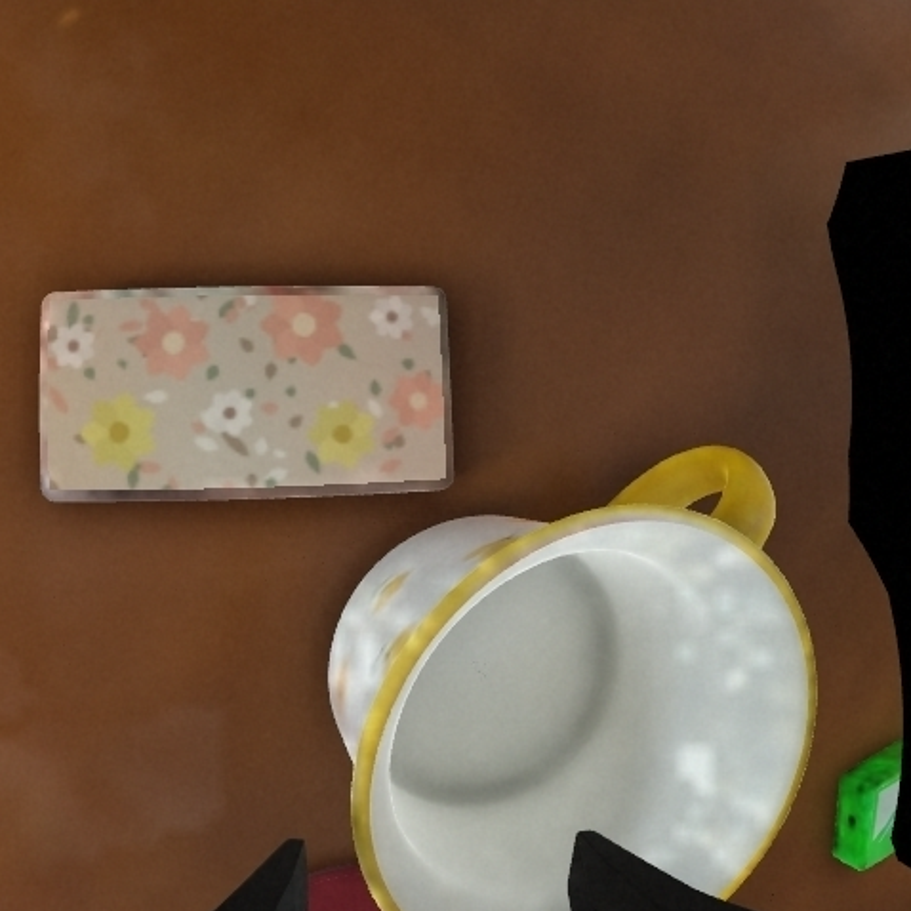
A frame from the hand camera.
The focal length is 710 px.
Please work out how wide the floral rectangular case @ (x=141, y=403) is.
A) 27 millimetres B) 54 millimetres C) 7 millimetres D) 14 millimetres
B
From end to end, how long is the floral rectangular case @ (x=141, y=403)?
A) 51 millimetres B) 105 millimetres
B
